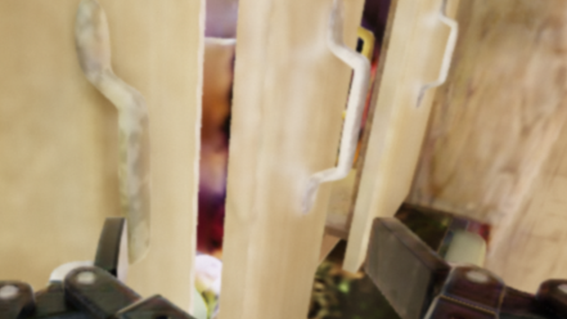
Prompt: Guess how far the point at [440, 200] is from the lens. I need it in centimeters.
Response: 93.3 centimeters or so.

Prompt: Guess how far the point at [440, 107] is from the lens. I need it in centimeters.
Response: 89.5 centimeters or so.

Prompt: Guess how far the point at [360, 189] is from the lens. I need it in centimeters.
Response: 54.9 centimeters or so.

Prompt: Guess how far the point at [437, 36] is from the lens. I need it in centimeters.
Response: 64.2 centimeters or so.

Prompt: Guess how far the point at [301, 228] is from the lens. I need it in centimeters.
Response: 31.7 centimeters or so.

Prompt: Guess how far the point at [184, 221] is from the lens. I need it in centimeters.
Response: 24.3 centimeters or so.

